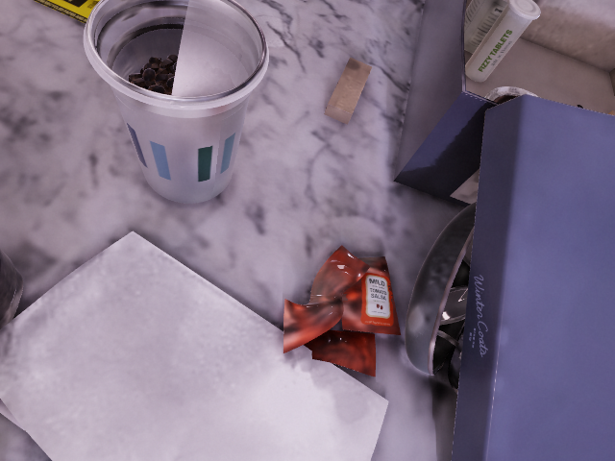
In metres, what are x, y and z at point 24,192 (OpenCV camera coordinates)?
(-0.204, -0.027, 0.292)

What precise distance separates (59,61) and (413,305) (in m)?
0.358

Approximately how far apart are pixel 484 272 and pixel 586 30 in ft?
1.450

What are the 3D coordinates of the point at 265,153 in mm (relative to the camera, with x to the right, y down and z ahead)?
(-37, -68, 356)

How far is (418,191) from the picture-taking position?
1.231 ft

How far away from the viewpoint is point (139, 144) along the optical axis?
0.837ft

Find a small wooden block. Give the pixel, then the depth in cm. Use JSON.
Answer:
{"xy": [347, 85], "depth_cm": 39.6}

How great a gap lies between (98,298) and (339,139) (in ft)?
0.797

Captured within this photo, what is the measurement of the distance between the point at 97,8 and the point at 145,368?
0.208m

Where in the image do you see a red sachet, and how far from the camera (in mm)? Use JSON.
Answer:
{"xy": [370, 316], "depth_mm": 297}

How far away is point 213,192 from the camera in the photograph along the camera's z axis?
12.22 inches

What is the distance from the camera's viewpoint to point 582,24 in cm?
49.8

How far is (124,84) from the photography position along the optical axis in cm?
19.8

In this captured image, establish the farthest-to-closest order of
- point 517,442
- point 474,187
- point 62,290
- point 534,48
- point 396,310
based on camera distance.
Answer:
point 534,48 → point 474,187 → point 396,310 → point 62,290 → point 517,442

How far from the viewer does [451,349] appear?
0.310 m

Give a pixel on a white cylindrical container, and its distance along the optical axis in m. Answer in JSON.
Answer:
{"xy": [496, 47], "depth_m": 0.426}

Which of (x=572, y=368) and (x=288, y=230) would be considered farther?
(x=288, y=230)

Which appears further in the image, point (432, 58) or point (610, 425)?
point (432, 58)

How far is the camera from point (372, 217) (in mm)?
350

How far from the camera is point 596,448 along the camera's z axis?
9.59 inches
